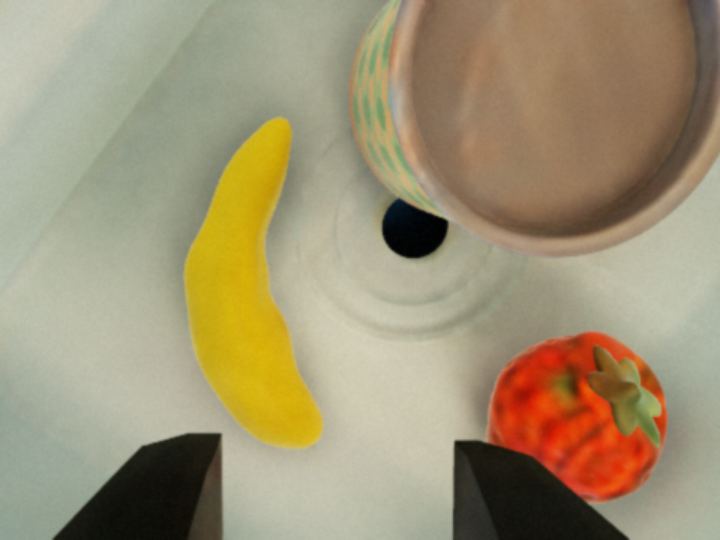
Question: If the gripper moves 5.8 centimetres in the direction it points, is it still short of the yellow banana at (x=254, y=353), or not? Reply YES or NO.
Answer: NO.

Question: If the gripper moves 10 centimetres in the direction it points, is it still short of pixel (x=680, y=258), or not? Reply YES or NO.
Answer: NO.

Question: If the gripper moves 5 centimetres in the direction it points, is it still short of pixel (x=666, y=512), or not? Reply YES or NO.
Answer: NO.

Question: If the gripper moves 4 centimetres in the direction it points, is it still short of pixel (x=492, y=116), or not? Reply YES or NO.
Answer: NO.

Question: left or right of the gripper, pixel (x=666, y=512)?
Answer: Right.

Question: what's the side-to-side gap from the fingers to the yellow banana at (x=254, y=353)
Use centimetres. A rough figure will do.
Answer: Left by 2 centimetres.

